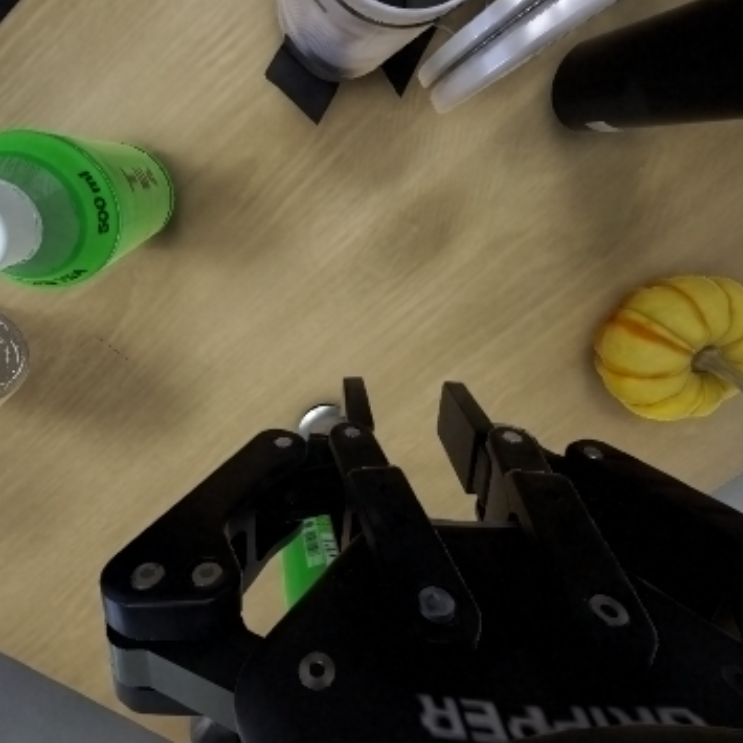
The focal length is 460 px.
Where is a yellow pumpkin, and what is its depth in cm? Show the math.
Location: (660, 333)
Edge pixels: (694, 276), (694, 416)
Apparent span = 416 − 276 = 140 px
Actual span ≈ 11.9 cm
Distance from the camera = focal length × actual span ÷ apparent span = 460 × 11.9 ÷ 140 = 39.1 cm
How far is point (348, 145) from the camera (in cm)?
34.4
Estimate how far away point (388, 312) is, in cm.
39.5
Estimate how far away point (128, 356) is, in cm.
38.4
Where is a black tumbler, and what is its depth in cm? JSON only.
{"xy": [704, 42], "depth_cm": 22.7}
